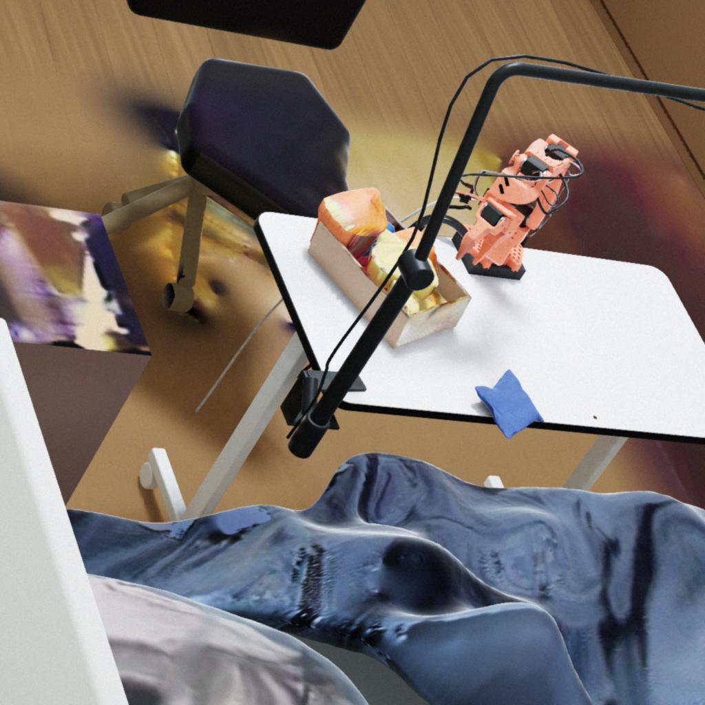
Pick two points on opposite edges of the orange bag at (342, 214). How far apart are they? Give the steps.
Actual size ≈ 10.4 cm
Opposite edges: (319, 205), (383, 231)
Apparent size = √((383 - 319)² + (231 - 205)²) = 69 px
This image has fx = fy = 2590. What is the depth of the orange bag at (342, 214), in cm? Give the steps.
Distance from the camera = focal length · actual size / apparent size = 2590 · 10.4 / 69 = 390.4 cm
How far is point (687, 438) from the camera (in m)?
4.016
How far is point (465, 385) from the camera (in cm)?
383.6
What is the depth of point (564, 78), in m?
3.367
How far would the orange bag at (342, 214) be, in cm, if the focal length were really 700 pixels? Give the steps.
Distance from the camera = focal length · actual size / apparent size = 700 · 10.4 / 69 = 105.5 cm
